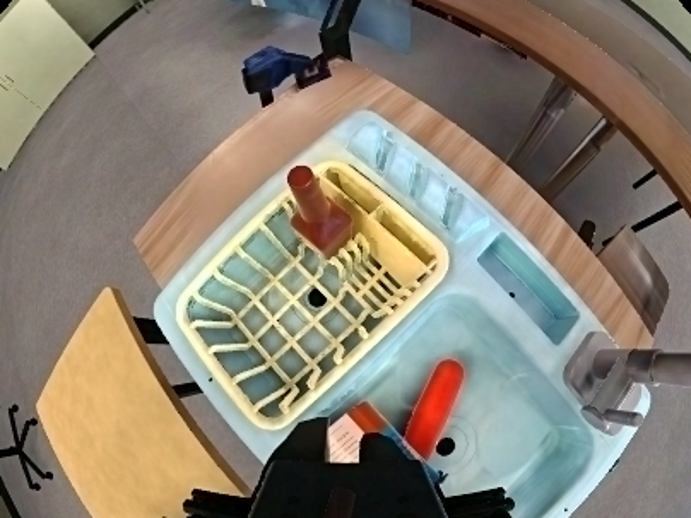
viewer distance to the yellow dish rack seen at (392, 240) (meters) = 0.208
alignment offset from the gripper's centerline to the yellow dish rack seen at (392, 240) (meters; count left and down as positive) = -0.033, -0.101
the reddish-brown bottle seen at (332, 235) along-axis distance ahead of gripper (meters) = 0.094
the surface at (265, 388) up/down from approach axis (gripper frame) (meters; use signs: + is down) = +0.019
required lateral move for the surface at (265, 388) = left
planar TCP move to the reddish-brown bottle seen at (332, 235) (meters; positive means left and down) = +0.008, -0.104
